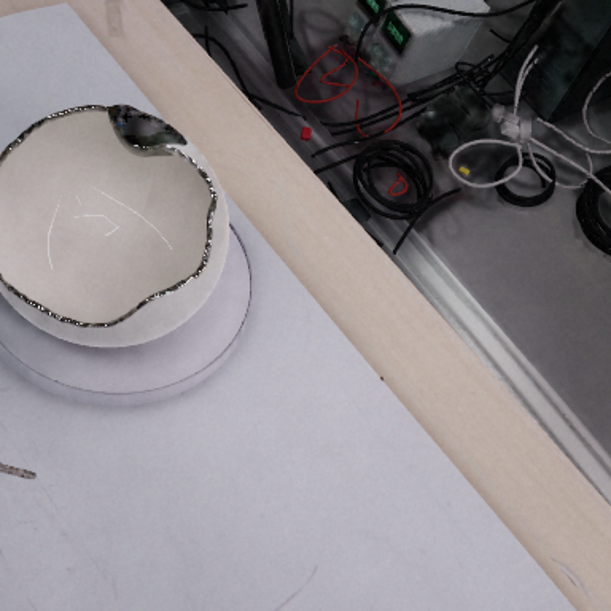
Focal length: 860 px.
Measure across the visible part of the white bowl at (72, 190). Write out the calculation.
Real size: about 13.2 cm
Opposite edges: (104, 105), (104, 346)
Size in the image = 346 - 105 = 241 px
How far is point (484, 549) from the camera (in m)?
0.511
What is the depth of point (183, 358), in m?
0.513
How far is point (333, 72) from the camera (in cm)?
157.3
